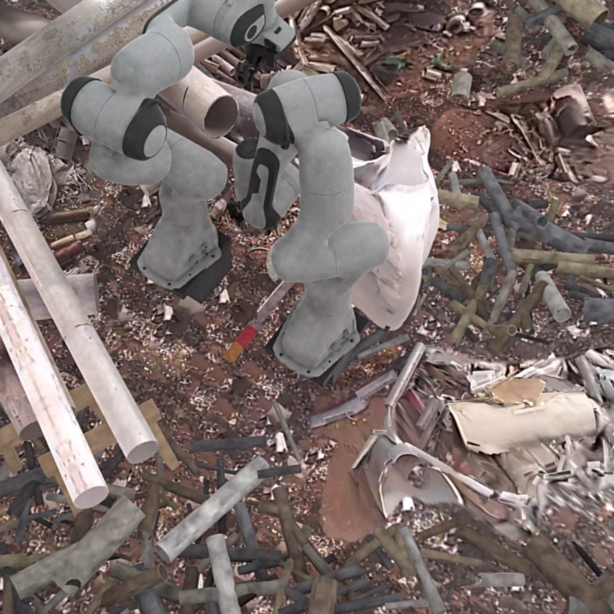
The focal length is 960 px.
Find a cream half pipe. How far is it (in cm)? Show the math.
Pixel: (487, 416)
Opposite edges: (452, 430), (593, 411)
Span in pixels = sqrt((593 - 452)^2 + (430 - 411)^2) = 142 px
Actual span ≈ 33.8 cm
Distance from the camera = focal length * actual span / span in pixels = 960 * 33.8 / 142 = 228.5 cm
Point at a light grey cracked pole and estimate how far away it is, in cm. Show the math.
Pixel: (92, 361)
Opposite edges: (53, 320), (81, 305)
Span in pixels = sqrt((81 - 53)^2 + (320 - 305)^2) = 32 px
Actual span ≈ 7.2 cm
Distance from the camera = focal length * actual span / span in pixels = 960 * 7.2 / 32 = 216.0 cm
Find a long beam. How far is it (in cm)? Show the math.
Pixel: (207, 113)
Opposite edges: (187, 119), (217, 84)
Span in pixels = sqrt((217 - 187)^2 + (119 - 84)^2) = 46 px
Actual span ≈ 10.8 cm
Distance from the camera = focal length * actual span / span in pixels = 960 * 10.8 / 46 = 225.4 cm
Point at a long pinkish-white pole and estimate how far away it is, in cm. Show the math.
Pixel: (42, 376)
Opposite edges: (24, 390), (56, 376)
Span in pixels = sqrt((56 - 24)^2 + (390 - 376)^2) = 35 px
Actual span ≈ 7.3 cm
Distance from the camera = focal length * actual span / span in pixels = 960 * 7.3 / 35 = 200.2 cm
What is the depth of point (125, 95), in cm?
181.7
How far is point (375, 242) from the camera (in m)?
2.02
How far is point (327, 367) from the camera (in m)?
2.29
